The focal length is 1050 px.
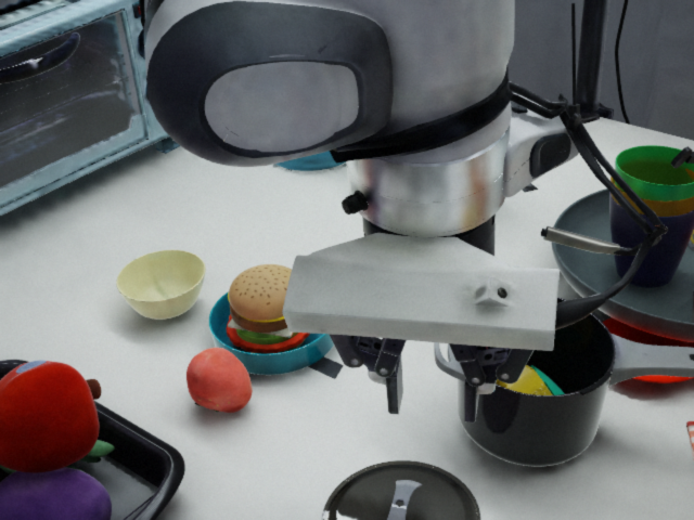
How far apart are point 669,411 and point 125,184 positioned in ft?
2.134

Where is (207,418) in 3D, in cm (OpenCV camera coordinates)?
(-11.3, 12.9, 84.9)

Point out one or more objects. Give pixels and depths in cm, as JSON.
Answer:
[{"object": "red toy apple", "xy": [54, 399], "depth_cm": 71.5}, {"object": "red toy fruit", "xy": [228, 391], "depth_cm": 82.6}]

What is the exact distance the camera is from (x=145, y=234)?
1.088 meters

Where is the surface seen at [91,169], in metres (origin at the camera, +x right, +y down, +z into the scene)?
(-0.280, -0.099, 1.146)

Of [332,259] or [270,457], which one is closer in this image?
[332,259]

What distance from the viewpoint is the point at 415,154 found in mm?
511

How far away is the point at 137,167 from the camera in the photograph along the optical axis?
121.0 centimetres

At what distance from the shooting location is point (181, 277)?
995 mm

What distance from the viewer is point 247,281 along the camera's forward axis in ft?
2.917

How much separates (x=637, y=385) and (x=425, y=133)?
427mm

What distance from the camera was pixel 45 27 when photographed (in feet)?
3.424

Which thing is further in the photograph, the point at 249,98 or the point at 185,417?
the point at 185,417

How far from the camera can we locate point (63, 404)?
0.716 meters

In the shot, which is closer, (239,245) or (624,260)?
(624,260)

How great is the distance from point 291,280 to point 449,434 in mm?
332

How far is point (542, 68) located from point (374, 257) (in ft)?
4.357

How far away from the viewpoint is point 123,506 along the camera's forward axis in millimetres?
773
